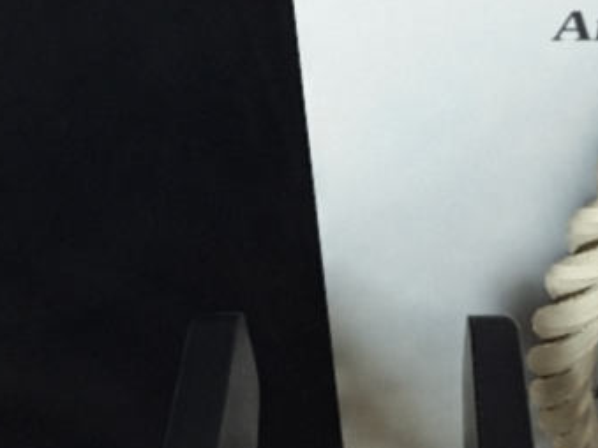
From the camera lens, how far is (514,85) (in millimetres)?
101

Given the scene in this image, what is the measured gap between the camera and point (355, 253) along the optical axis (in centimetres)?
13.0

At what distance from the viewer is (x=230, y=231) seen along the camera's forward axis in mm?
132

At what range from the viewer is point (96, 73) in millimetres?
109

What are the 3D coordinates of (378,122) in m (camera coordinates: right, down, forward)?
(0.011, -0.014, 0.108)

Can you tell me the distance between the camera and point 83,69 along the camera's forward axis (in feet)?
0.357

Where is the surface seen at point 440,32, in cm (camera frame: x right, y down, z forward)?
(1.8, -2.4, 9.6)

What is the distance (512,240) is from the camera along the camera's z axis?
125mm

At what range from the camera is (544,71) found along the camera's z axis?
0.099 m

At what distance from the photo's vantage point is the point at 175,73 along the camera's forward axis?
0.354 feet

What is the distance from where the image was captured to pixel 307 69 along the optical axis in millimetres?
102
